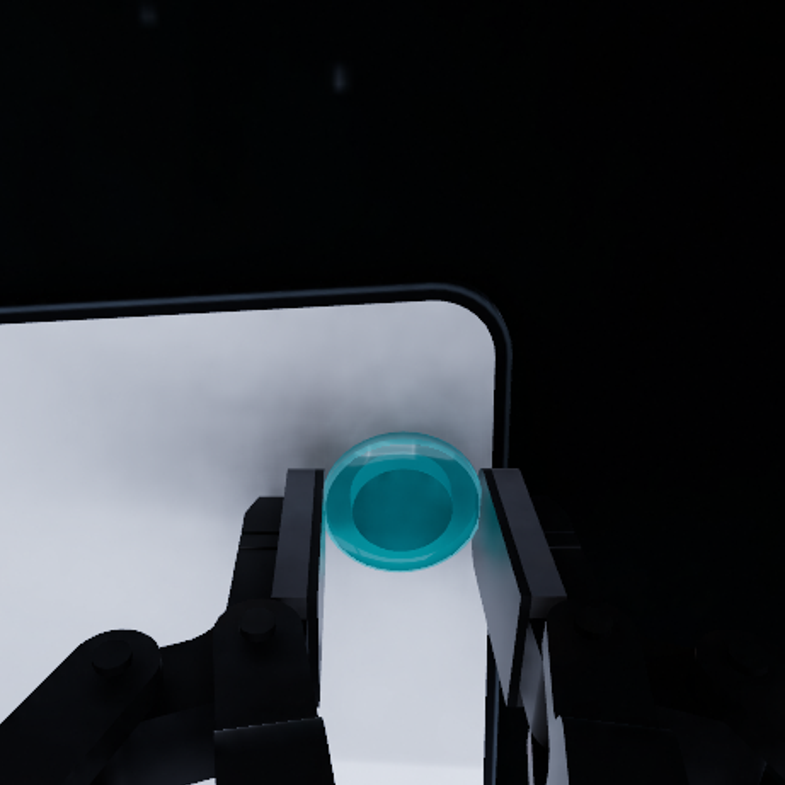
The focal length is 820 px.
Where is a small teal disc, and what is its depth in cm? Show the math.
Position in the image: (402, 474)
Endpoints: (325, 501), (479, 501)
Size in pixels = 479 − 325 = 154 px
True size ≈ 2.8 cm
Distance = focal length × true size / size in pixels = 820 × 2.8 / 154 = 14.9 cm
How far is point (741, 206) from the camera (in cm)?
14.0
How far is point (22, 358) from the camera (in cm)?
14.7
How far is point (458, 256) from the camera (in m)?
0.144
